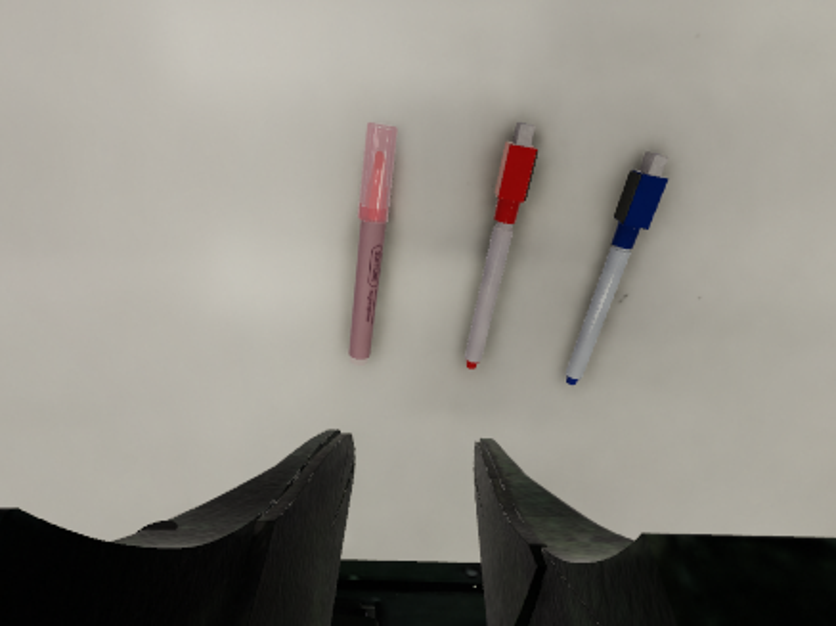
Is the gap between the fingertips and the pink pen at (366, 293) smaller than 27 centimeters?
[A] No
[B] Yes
[B]
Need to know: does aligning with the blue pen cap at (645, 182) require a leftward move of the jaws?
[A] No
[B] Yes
[A]
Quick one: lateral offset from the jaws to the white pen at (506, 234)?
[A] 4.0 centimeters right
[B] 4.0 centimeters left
[A]
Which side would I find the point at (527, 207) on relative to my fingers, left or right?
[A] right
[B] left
[A]
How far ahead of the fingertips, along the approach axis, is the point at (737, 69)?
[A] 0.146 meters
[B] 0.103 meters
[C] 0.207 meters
[A]
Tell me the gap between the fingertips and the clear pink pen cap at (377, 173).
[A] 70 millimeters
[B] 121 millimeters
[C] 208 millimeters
[B]
